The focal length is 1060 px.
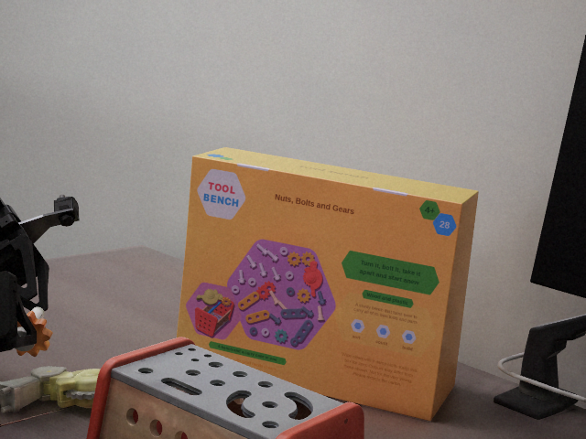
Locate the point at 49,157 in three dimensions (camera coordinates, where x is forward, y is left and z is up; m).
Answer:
(2.434, 0.558, 0.142)

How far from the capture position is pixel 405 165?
1747mm

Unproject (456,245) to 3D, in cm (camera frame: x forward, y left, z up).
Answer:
(137.5, -21.2, -3.4)

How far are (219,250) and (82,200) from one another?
0.95 m

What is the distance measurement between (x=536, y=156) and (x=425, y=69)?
243mm

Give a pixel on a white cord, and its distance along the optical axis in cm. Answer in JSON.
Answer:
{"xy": [571, 395], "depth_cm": 148.5}

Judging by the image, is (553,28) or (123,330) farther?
(123,330)

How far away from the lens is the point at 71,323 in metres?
1.67

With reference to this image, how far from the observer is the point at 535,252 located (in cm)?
159.8

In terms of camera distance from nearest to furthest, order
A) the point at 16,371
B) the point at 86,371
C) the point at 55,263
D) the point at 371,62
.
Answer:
the point at 86,371, the point at 16,371, the point at 371,62, the point at 55,263

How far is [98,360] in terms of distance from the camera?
5.009ft

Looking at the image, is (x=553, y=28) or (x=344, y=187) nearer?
(x=344, y=187)

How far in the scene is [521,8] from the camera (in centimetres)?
157.3

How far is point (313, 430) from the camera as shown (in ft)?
3.25

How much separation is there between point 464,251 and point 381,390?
0.725 feet

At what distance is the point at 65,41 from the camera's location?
2.35 meters

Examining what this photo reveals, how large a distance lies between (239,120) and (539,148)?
63.8cm

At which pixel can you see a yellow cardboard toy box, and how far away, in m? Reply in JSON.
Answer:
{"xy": [320, 236], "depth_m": 1.437}

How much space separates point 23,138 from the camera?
2.50m
